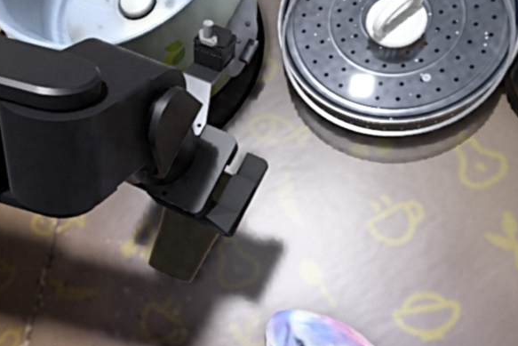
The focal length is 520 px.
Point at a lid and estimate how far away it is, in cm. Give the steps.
Location: (371, 20)
Edge pixels: (281, 36), (515, 36)
Apparent span = 515 - 281 = 234 px
Actual span ≈ 22.2 cm
Distance = focal length × actual span / apparent span = 520 × 22.2 / 234 = 49.3 cm
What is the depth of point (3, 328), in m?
0.593
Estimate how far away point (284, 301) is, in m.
0.535
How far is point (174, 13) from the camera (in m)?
0.409
